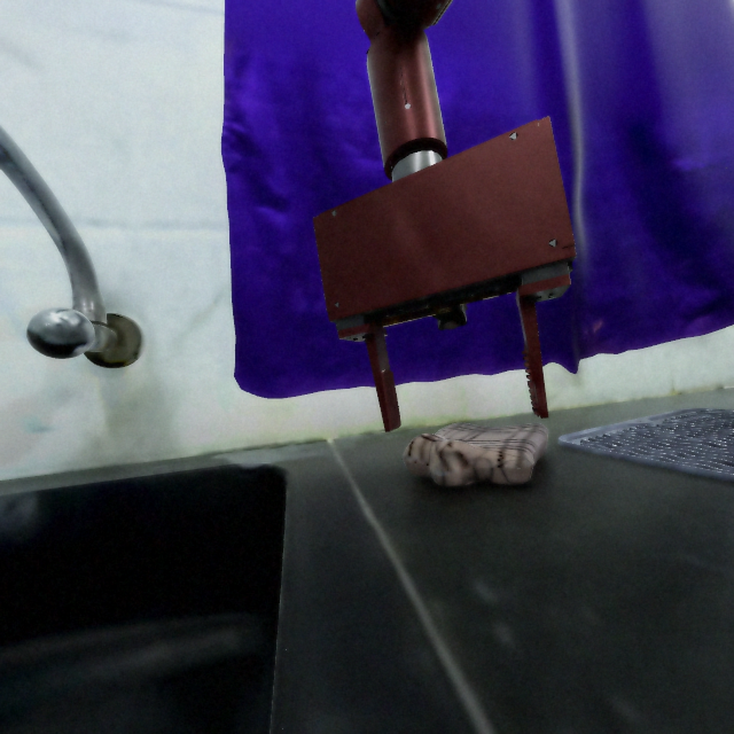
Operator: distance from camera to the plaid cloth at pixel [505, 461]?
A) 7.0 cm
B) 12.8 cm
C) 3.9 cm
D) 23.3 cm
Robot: D
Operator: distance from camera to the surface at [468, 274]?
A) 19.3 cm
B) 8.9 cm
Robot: A
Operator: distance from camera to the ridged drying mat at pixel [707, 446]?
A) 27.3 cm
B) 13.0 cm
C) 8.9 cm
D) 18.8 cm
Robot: A
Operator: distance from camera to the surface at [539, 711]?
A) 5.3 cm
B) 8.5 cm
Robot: B
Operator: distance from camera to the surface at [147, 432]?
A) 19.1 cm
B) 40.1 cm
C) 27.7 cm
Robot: B
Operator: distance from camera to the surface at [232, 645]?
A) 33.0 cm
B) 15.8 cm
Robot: A
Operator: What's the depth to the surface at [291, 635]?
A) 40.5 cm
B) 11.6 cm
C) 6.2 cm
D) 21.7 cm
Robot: B
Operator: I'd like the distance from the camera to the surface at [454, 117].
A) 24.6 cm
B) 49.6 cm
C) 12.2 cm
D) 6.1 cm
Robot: B
